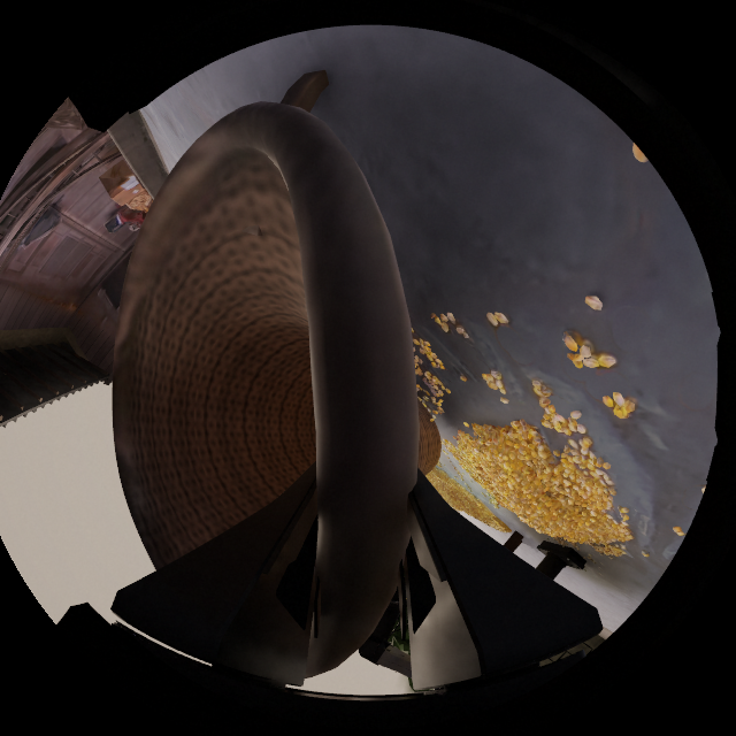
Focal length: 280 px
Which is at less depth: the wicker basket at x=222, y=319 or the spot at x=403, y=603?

spot at x=403, y=603

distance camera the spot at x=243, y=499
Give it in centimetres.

40.6

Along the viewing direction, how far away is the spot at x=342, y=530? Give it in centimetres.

6.2

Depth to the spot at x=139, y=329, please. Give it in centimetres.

31.4

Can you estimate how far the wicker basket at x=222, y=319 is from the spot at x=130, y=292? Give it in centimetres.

14.9

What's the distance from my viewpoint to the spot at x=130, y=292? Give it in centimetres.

27.4

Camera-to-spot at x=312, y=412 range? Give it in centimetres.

57.9

